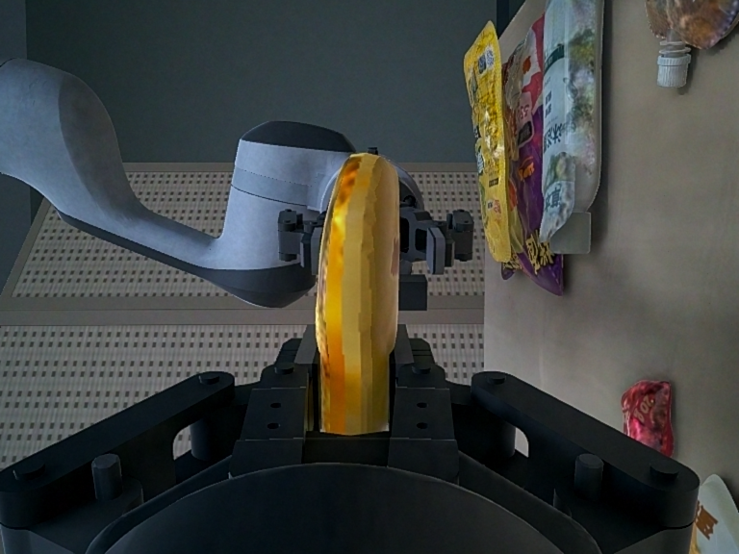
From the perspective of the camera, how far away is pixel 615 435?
12.8cm

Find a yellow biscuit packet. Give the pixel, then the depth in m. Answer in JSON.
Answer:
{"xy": [373, 221], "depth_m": 0.153}

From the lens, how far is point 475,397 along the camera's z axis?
152mm

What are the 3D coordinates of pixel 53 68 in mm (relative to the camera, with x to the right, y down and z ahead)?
(-292, -193, 570)

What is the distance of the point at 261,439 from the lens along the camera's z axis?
0.381 ft

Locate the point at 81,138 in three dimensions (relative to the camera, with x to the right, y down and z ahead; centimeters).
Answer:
(-26.0, -12.5, 55.7)

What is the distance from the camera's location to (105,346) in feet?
4.127

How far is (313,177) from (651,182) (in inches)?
11.20

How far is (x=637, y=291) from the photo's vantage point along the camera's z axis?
0.454 metres

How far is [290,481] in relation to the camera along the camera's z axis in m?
0.067

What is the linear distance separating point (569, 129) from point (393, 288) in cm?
38.4

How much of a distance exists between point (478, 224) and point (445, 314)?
0.278 meters

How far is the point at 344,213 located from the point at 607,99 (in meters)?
0.428

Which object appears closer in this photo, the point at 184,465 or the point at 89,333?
the point at 184,465

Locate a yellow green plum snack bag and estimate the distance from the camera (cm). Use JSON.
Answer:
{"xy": [493, 194], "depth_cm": 64.8}

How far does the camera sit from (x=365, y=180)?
15.5cm

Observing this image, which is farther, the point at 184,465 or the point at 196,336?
the point at 196,336

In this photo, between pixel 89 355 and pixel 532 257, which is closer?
pixel 532 257

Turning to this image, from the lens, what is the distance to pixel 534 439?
135 millimetres
